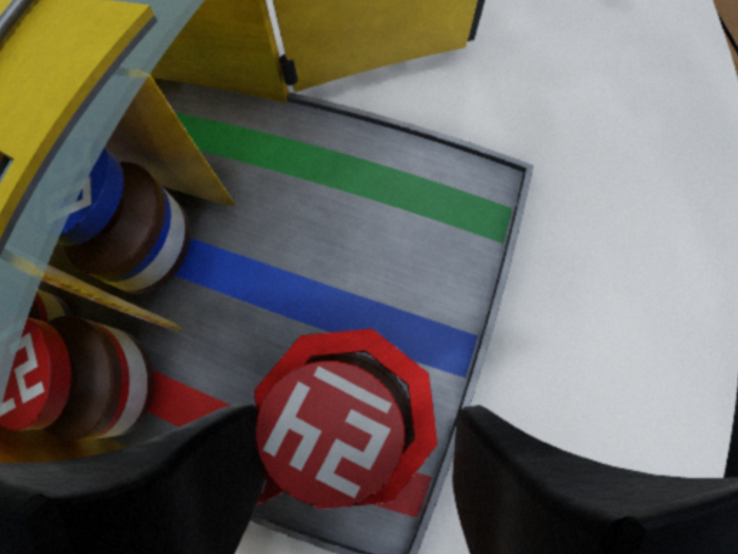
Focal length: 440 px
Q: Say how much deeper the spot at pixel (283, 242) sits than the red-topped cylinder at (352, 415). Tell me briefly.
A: Around 2.8 in, I think.
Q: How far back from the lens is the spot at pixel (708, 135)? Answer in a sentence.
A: The depth is 7.4 in.
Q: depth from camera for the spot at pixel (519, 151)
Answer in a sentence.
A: The depth is 7.1 in.
